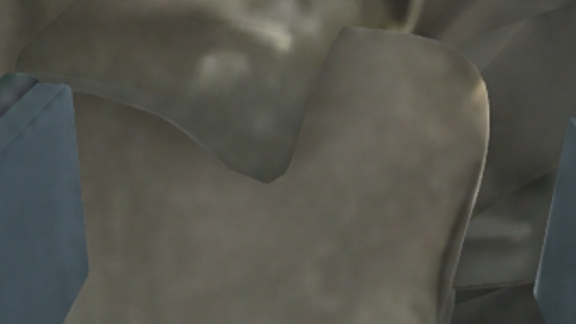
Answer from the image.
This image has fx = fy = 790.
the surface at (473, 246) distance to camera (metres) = 0.287
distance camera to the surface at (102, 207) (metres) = 0.277
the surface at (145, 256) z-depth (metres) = 0.275
